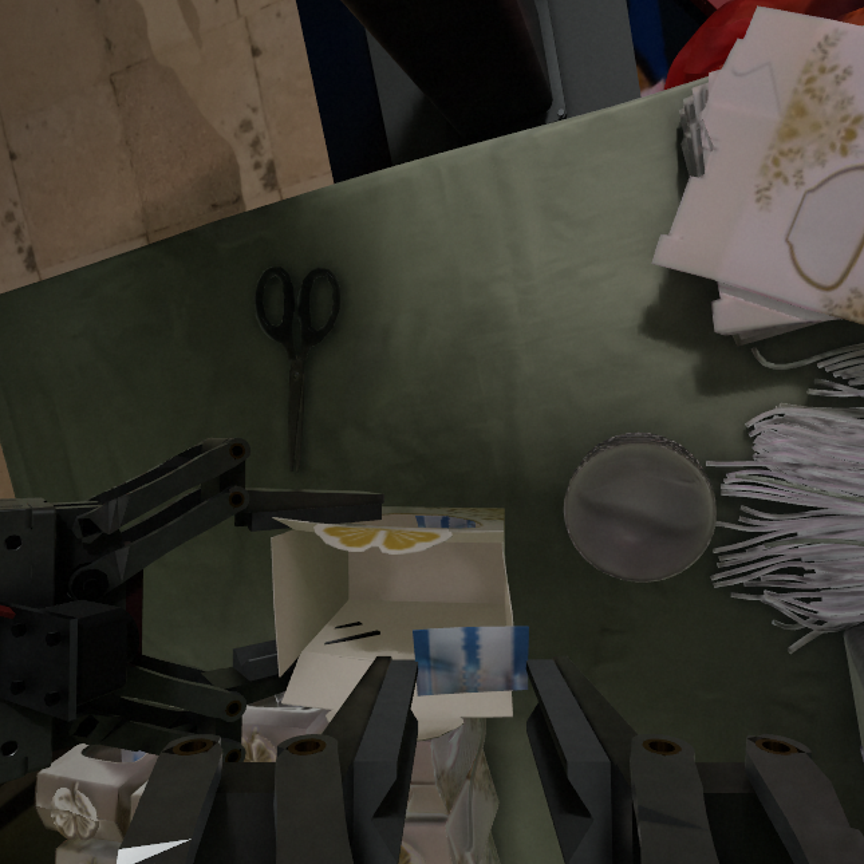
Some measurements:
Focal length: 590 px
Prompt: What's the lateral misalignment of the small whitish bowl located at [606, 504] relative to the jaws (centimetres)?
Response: right by 8.9 centimeters

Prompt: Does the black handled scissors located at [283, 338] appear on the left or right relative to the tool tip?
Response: left

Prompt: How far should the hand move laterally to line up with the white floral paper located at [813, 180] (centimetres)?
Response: right by 18.4 centimeters

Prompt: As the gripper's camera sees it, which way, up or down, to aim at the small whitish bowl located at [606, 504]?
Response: up

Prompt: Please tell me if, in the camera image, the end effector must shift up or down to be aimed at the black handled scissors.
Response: up

